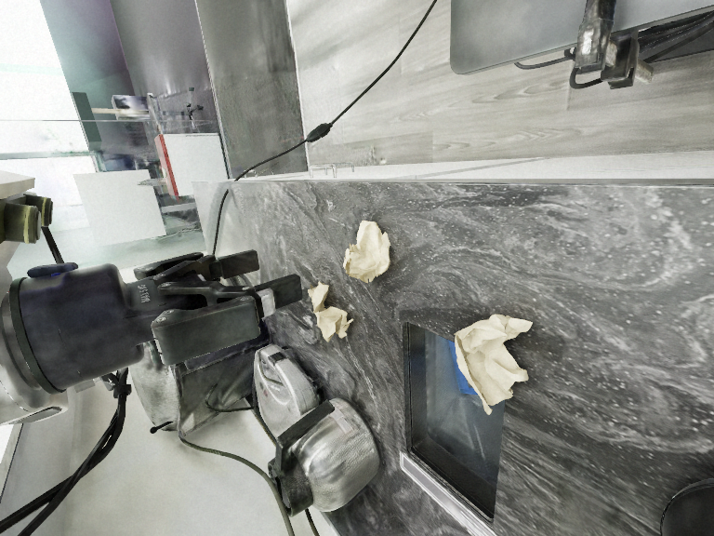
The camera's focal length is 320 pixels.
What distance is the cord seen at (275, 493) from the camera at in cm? 49.7 cm.
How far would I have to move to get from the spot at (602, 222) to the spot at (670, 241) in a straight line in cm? 3.8 cm.
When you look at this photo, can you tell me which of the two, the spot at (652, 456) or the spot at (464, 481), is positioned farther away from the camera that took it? The spot at (464, 481).
